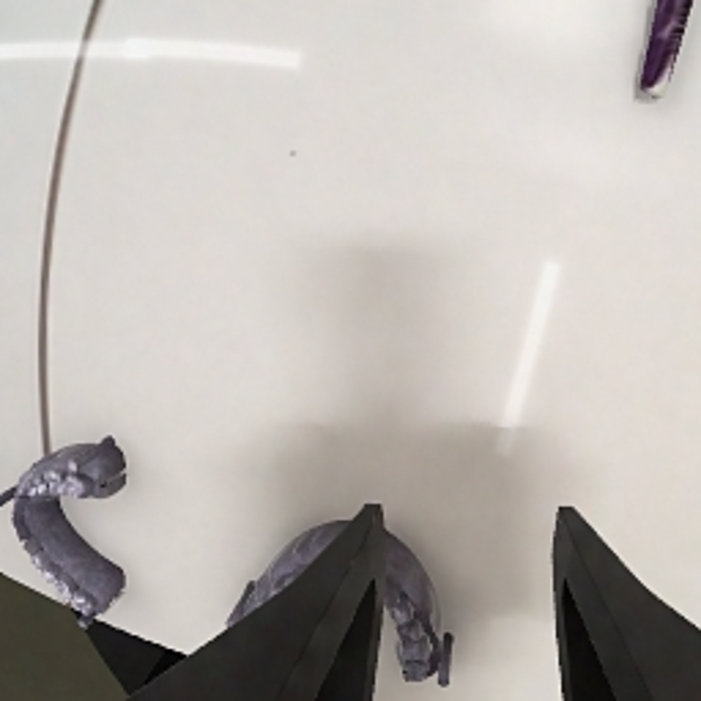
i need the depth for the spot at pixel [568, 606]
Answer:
3.4 inches.
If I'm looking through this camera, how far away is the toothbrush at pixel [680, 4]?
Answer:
4.8 inches.
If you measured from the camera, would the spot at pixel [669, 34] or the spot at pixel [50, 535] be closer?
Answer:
The spot at pixel [669, 34].
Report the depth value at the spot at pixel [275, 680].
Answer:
2.1 inches.
